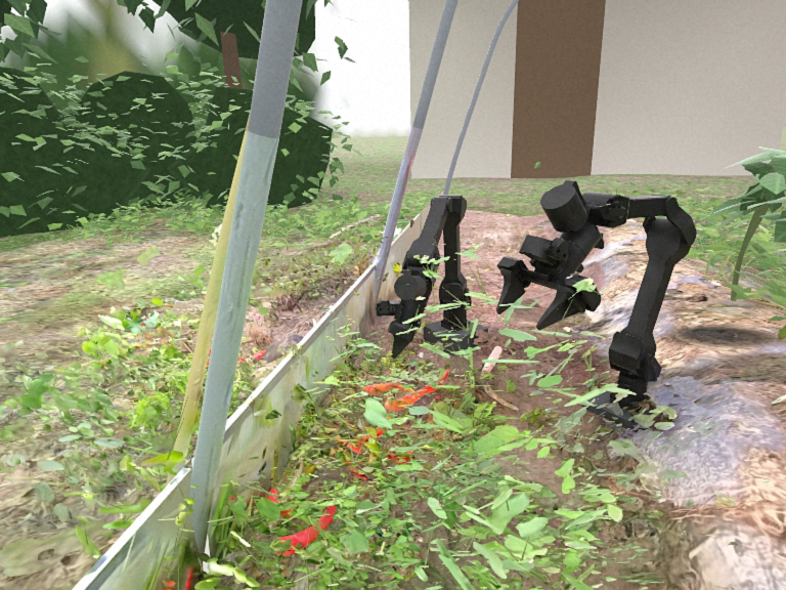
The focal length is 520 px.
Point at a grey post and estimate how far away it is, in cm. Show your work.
Location: (404, 167)
Opposite edges: (374, 290), (416, 128)
Size in the image = sqrt((416 - 374)^2 + (290 - 128)^2) = 167 px
Physical size ≈ 49.6 cm
Distance = focal length * physical size / size in the image = 520 * 49.6 / 167 = 154.4 cm
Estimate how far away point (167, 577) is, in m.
0.653
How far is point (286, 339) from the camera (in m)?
1.345
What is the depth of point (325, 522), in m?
0.840
